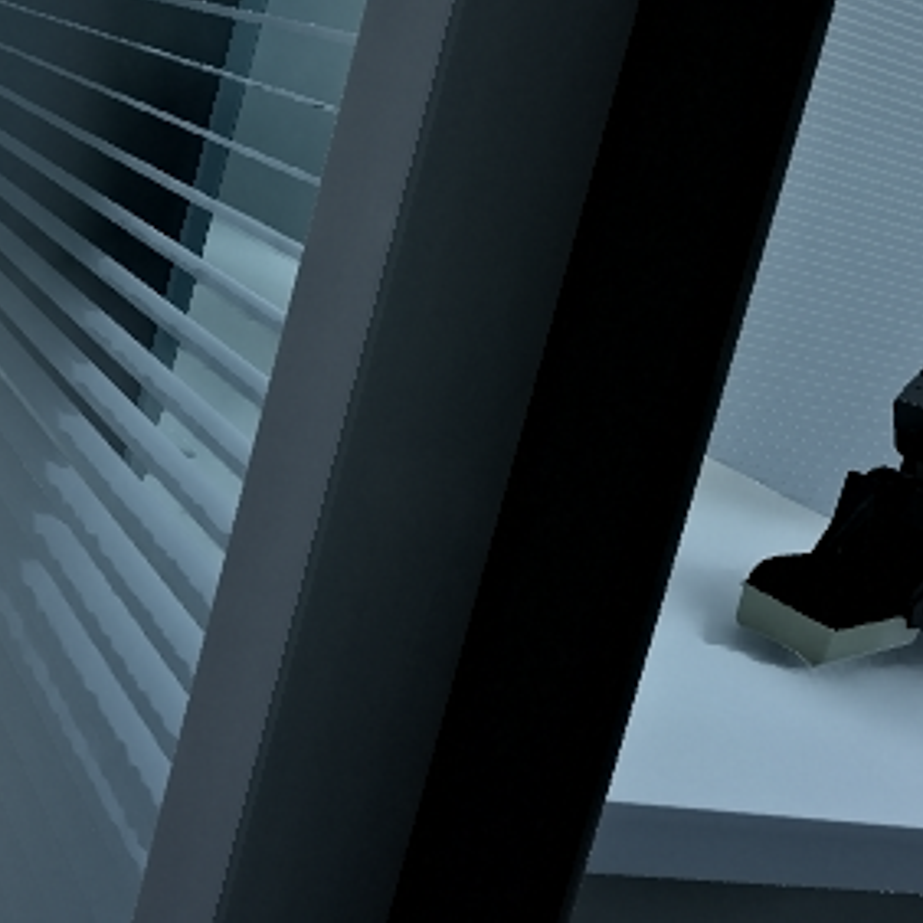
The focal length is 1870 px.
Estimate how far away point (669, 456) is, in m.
0.452
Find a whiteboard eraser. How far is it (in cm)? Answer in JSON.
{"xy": [842, 616], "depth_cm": 89.0}
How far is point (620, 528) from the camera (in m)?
0.451
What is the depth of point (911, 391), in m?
0.995
